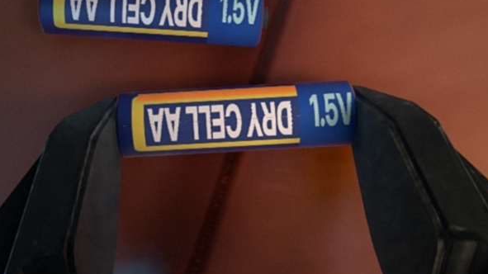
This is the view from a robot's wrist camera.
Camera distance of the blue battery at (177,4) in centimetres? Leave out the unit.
12.0

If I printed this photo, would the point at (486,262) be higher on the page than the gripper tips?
no

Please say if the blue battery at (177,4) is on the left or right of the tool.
left

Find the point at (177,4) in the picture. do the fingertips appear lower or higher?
lower

